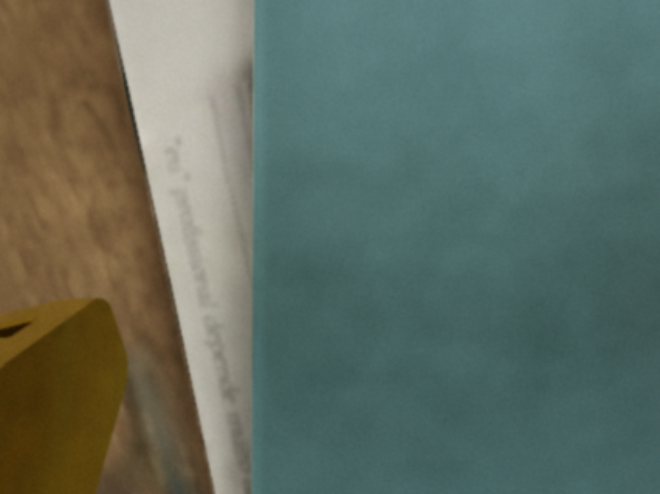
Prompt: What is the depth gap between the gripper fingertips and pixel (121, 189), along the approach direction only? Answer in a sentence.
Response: Moving straight along its axis, the tool tip reaches the level of pixel (121, 189) after 2.4 inches.

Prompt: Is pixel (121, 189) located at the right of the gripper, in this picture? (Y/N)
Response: N

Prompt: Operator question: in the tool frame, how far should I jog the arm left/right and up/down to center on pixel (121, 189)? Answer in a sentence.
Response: To line the gripper up with pixel (121, 189) in its own frame, it should move 3.0 inches left and 0.9 inches down.

